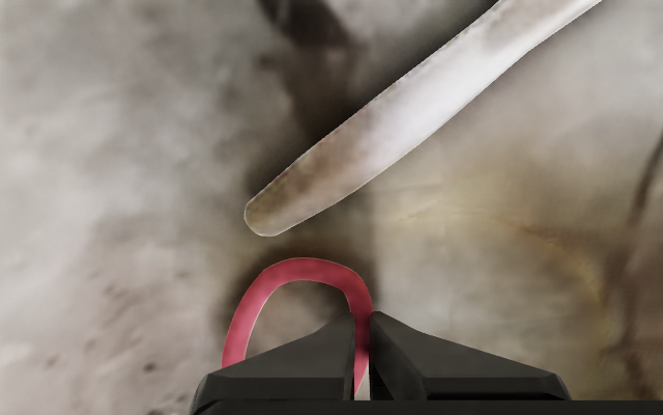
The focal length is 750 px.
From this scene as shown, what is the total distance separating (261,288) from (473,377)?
7.3 cm

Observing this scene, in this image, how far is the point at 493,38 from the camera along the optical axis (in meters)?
0.125

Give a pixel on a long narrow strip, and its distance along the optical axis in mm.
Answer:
(438,73), 130 mm

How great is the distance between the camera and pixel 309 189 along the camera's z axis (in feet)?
0.467

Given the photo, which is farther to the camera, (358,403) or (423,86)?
(423,86)

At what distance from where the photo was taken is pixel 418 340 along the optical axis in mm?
128

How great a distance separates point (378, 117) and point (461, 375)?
0.172ft

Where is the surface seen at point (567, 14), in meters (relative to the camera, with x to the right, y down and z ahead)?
(0.038, -0.032, 0.123)

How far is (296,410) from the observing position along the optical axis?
0.092 m

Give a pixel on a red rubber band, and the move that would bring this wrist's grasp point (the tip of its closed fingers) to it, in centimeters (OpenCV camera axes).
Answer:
[347,282], offset (-0.3, -1.4, -1.4)

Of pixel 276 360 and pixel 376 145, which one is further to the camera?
pixel 376 145

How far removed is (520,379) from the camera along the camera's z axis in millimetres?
98

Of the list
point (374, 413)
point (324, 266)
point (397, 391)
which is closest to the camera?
point (374, 413)

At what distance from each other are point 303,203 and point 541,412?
6.6cm

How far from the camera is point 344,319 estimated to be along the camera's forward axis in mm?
157

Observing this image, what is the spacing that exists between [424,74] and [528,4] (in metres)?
0.020

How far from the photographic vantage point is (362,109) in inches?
5.39

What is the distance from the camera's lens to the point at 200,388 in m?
0.099

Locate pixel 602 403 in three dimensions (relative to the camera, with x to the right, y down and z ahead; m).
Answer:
(0.033, 0.024, 0.093)
